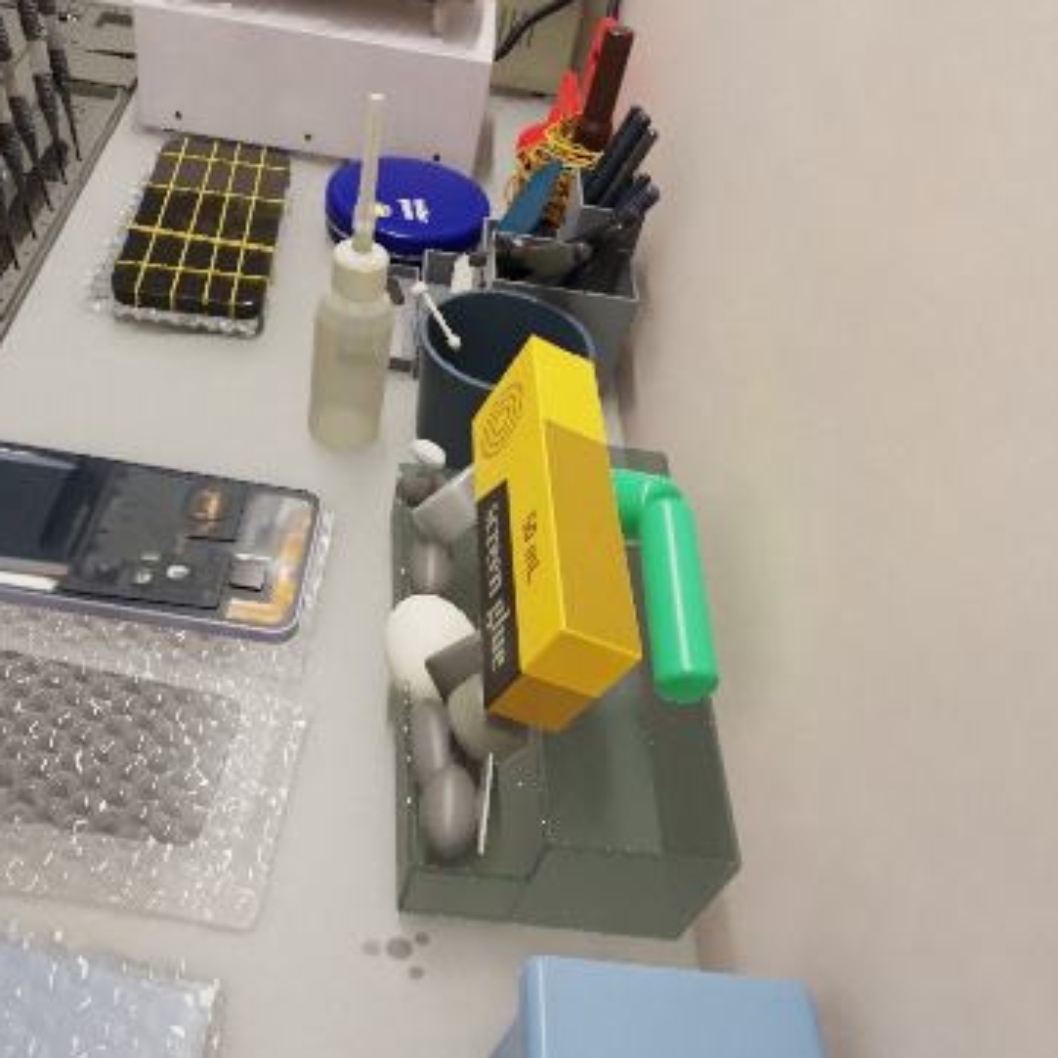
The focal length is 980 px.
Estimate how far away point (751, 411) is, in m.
0.335
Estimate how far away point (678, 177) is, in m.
0.454
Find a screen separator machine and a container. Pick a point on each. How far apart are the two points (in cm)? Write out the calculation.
Screen separator machine: at (262, 33), depth ≈ 56.0 cm
Container: at (543, 704), depth ≈ 28.1 cm
Offset in the image plane ≈ 38.7 cm
Depth offset = 56.0 − 28.1 = 27.9 cm
Total distance = √(offset in the image plane² + depth offset²) = √(38.7² + 27.9²) = 47.7 cm
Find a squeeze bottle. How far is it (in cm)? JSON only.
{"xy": [347, 385], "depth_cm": 41.2}
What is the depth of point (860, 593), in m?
0.250
